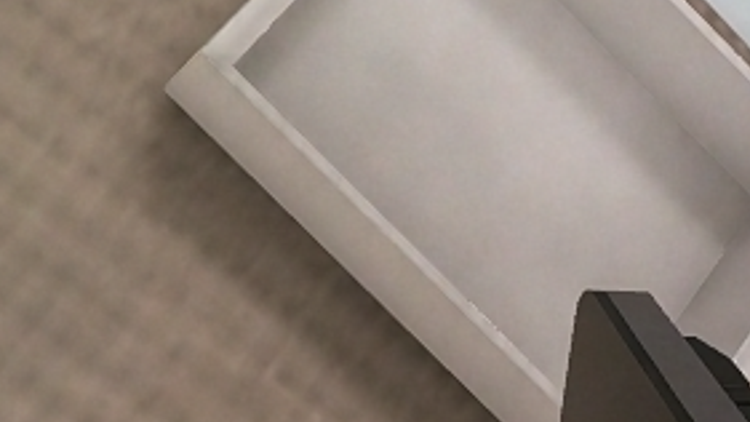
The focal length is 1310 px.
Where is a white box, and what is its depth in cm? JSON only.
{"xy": [503, 49], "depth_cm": 31.6}
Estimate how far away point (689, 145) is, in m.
0.327
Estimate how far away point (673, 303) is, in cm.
31.8
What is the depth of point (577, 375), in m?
0.147
